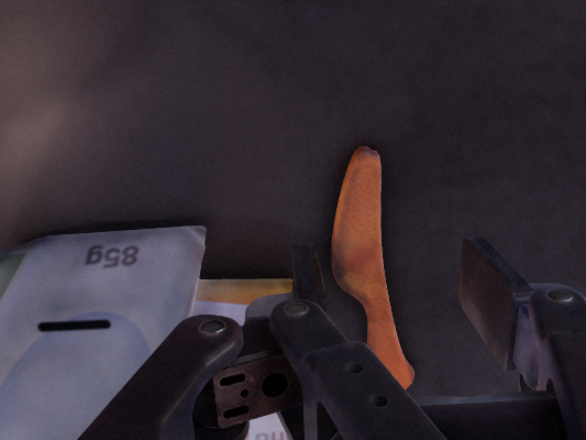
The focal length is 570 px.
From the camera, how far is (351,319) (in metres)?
0.283

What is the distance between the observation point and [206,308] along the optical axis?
0.770ft

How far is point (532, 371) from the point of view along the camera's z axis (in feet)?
0.423

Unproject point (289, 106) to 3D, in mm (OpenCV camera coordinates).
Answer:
(-1, -39, 195)

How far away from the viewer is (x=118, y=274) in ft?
0.662

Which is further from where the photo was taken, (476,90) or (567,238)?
(567,238)

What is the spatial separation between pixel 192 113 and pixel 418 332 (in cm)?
16.8

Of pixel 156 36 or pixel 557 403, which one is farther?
pixel 156 36

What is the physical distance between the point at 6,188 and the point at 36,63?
0.197ft

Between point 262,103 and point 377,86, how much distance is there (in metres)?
0.039

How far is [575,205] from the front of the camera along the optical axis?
23.2cm

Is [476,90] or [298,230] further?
[298,230]

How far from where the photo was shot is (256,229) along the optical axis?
0.237m

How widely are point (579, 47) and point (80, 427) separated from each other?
0.629 feet

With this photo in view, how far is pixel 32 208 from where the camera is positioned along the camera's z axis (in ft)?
0.739

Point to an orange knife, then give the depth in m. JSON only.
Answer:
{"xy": [365, 262], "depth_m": 0.245}

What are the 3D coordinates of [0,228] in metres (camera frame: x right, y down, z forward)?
(-0.121, 0.003, 0.232)

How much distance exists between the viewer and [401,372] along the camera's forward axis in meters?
0.310
